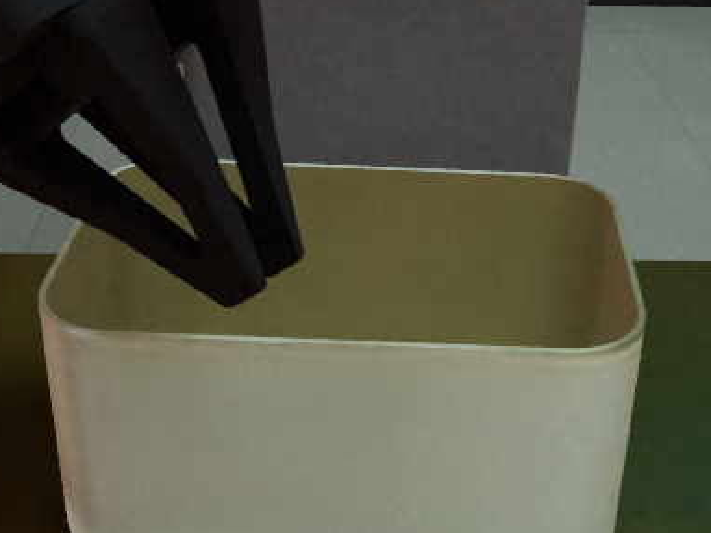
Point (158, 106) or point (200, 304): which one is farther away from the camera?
point (200, 304)
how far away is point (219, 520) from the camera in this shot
about 36.1 cm
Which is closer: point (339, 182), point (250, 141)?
point (250, 141)
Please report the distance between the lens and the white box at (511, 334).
about 44.6 cm
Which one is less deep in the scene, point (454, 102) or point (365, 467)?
point (365, 467)
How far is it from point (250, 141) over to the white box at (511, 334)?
about 17.5 cm
